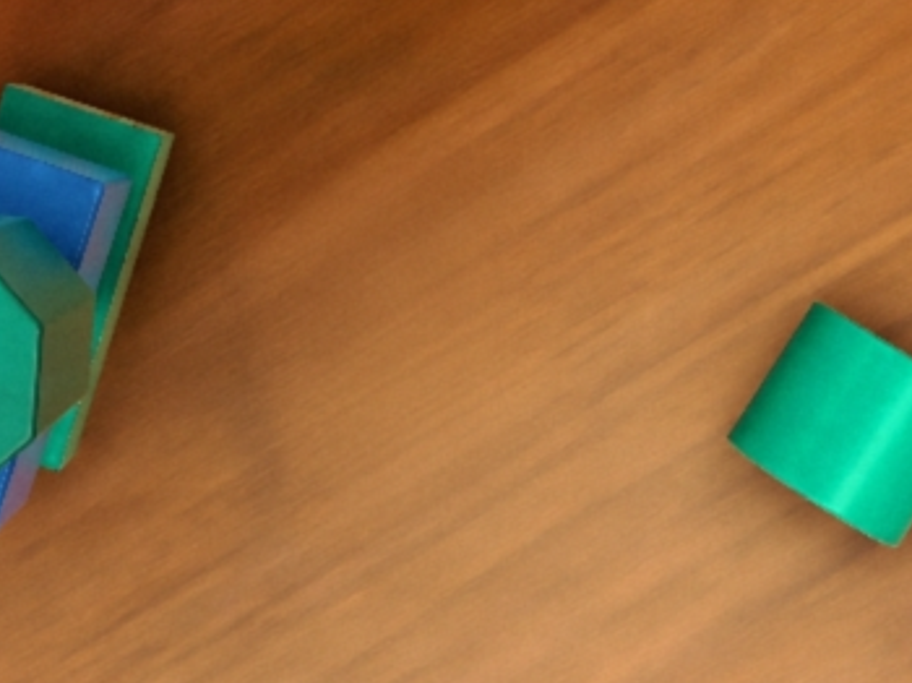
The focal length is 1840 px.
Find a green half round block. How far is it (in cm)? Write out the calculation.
Location: (861, 441)
Edges: (807, 499), (902, 352)
Span in pixels = √((902 − 807)² + (499 − 352)²) = 175 px
Real span ≈ 3.0 cm
Depth = focal length × real span / span in pixels = 1840 × 3.0 / 175 = 31.5 cm
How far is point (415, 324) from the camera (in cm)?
33.0
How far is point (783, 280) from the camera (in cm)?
32.9
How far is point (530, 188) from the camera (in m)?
0.327
